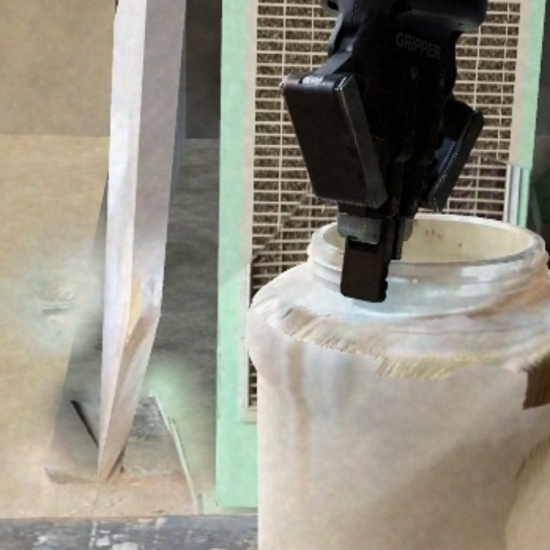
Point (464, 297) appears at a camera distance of 44.7 centimeters.
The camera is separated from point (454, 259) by 56.1 centimeters.
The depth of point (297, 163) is 176.1 centimeters.
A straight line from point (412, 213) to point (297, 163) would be 131.7 centimeters long.
